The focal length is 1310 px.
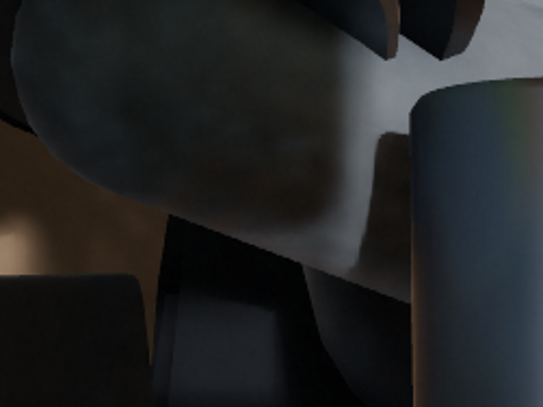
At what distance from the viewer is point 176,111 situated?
0.350ft

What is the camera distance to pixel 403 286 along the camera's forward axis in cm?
14.0

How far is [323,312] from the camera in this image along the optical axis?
7.51 inches

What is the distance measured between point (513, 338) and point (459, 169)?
0.043ft

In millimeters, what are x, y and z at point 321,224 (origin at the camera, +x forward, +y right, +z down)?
(123, 5, 2)

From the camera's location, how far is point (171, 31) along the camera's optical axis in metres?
0.10

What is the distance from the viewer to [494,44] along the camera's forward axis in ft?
0.44

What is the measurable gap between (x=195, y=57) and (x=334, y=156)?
0.02 meters

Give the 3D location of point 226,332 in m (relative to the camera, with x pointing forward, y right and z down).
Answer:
(0.213, -0.007, 0.021)

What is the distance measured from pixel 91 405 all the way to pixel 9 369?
0.44 inches

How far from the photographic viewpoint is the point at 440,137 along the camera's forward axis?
98mm

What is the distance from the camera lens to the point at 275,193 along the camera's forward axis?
0.12 metres

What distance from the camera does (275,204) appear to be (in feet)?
0.39

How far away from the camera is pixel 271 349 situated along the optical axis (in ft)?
0.69

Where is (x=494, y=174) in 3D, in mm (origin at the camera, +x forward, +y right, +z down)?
(94, 16, -2)

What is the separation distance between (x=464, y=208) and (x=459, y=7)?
0.03m
